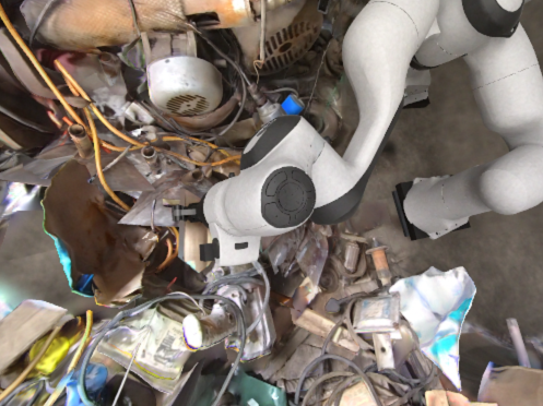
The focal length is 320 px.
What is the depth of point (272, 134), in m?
0.404
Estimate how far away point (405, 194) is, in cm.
93.0
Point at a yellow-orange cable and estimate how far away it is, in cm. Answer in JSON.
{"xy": [51, 86], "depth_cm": 56.0}
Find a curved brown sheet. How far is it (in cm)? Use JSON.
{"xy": [81, 211], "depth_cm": 55.0}
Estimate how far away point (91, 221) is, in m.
0.569
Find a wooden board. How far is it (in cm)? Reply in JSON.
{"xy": [25, 314], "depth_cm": 54.4}
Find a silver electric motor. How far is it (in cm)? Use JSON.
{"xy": [179, 54], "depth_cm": 63.1}
